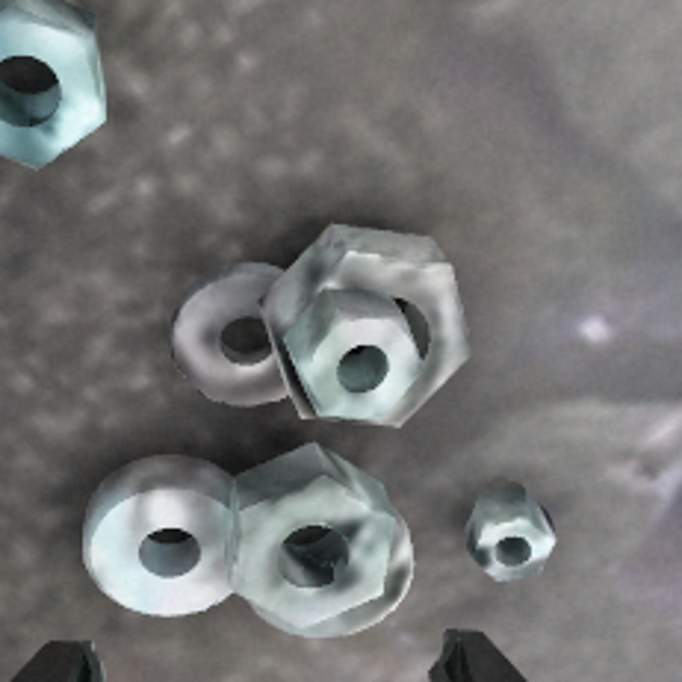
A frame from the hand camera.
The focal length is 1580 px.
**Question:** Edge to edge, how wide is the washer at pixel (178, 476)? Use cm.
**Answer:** Something like 1.8 cm.

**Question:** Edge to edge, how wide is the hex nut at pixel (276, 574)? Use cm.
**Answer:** Something like 2.2 cm.

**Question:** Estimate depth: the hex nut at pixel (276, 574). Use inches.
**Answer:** About 7.5 in.

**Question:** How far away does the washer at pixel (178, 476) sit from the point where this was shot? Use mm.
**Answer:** Looks like 195 mm.

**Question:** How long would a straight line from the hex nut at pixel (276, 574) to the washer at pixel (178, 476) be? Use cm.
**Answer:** Roughly 1.7 cm in a straight line.

